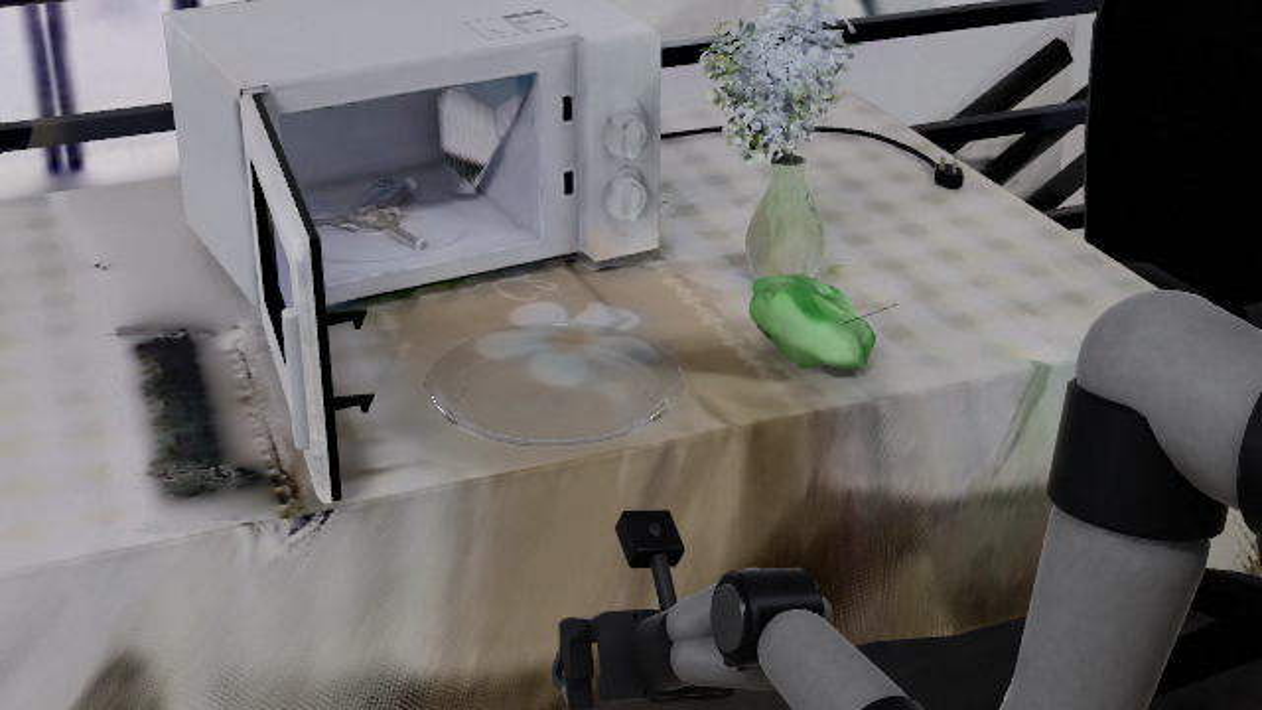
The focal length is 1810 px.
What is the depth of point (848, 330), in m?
1.736
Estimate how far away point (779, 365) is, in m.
1.778
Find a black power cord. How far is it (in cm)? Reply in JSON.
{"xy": [957, 176], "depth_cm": 218.4}
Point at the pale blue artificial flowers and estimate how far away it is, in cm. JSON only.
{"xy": [768, 129], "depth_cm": 187.1}
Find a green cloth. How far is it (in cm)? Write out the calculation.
Position in the image: (797, 302)
Edges: (766, 276), (859, 369)
Span in pixels = sqrt((859 - 766)**2 + (369 - 276)**2) = 132 px
Physical span ~ 13.5 cm
Distance from the camera = focal length * physical span / span in pixels = 1810 * 13.5 / 132 = 185.1 cm
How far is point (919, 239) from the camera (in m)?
2.054
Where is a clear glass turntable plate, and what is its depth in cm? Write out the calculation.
Position in the image: (553, 385)
Edges: (424, 384), (684, 384)
Span in pixels = 684 - 424 = 260 px
Physical span ~ 24.5 cm
Distance from the camera = focal length * physical span / span in pixels = 1810 * 24.5 / 260 = 170.6 cm
